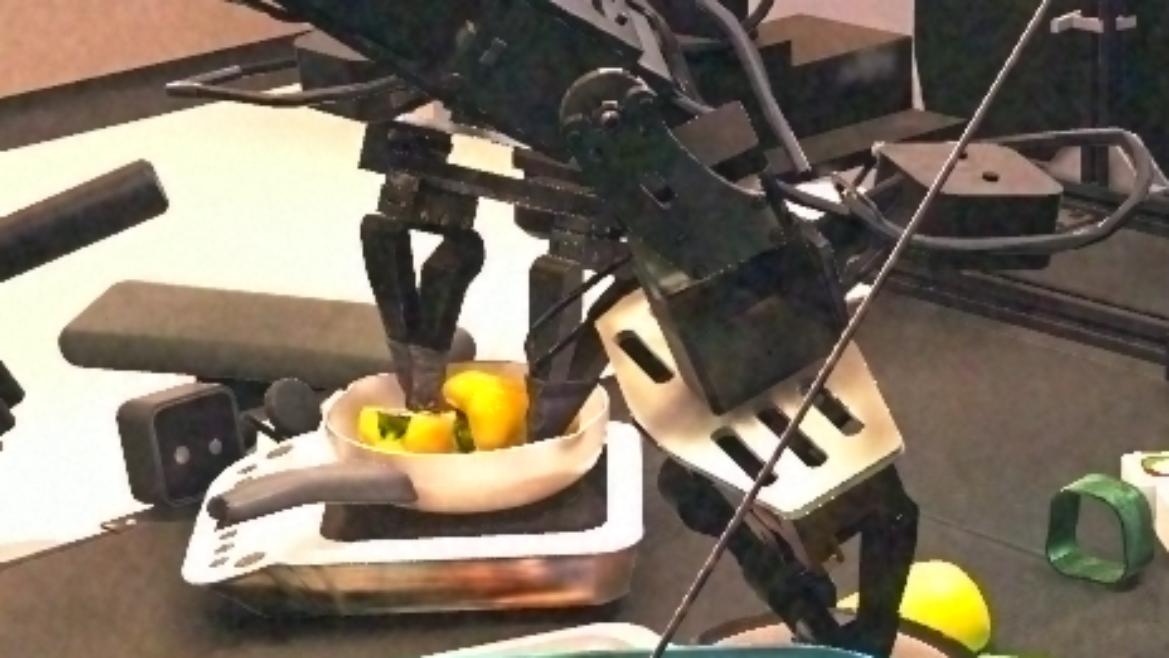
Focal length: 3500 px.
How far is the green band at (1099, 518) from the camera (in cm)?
138.7
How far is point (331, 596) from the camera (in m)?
1.35
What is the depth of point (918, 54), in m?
2.04
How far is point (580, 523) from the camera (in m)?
1.38
